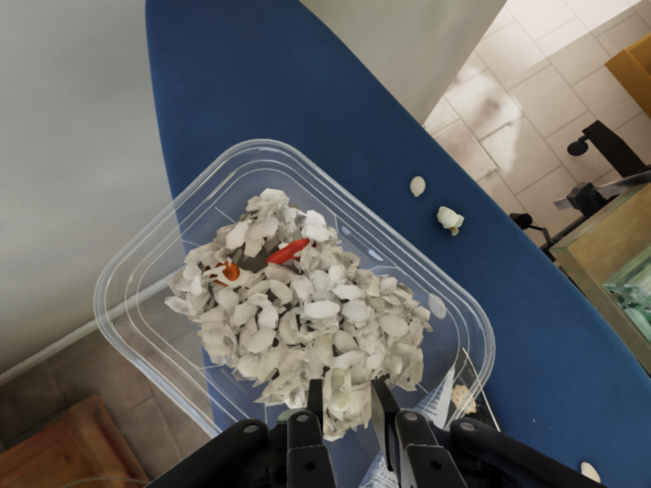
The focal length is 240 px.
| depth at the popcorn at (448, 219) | 19.3cm |
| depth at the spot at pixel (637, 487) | 18.8cm |
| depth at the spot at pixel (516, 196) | 117.2cm |
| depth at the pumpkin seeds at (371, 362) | 14.7cm |
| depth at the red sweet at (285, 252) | 15.5cm |
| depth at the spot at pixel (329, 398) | 14.0cm |
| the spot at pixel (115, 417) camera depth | 99.5cm |
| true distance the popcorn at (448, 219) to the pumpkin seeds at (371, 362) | 12.5cm |
